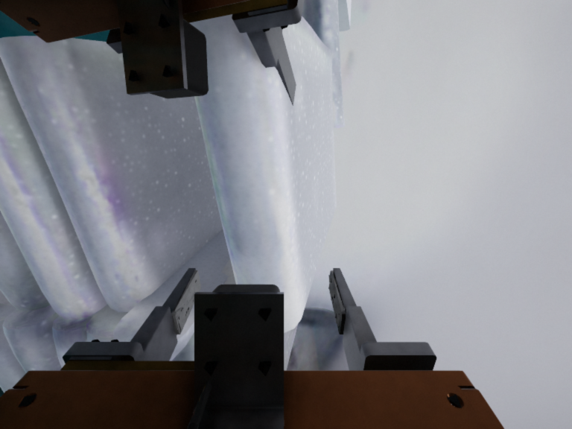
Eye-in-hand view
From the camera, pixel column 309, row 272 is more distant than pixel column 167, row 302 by 4.3 inches.
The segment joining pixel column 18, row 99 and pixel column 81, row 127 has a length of 1.5 inches.
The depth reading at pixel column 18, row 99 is 6.6 inches.
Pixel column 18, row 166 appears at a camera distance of 7.1 inches.
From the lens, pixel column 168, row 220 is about 10.4 inches away.
